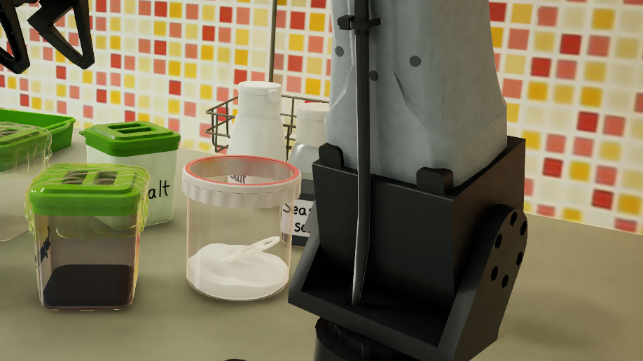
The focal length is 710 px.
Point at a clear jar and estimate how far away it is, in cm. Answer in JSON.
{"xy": [243, 243], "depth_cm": 49.0}
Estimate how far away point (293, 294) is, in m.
0.316
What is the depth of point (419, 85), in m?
0.256
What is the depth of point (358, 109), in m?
0.266
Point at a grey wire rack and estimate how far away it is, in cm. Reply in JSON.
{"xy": [271, 69], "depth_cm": 84.6}
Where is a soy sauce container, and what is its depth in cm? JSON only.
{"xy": [113, 213], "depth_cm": 45.7}
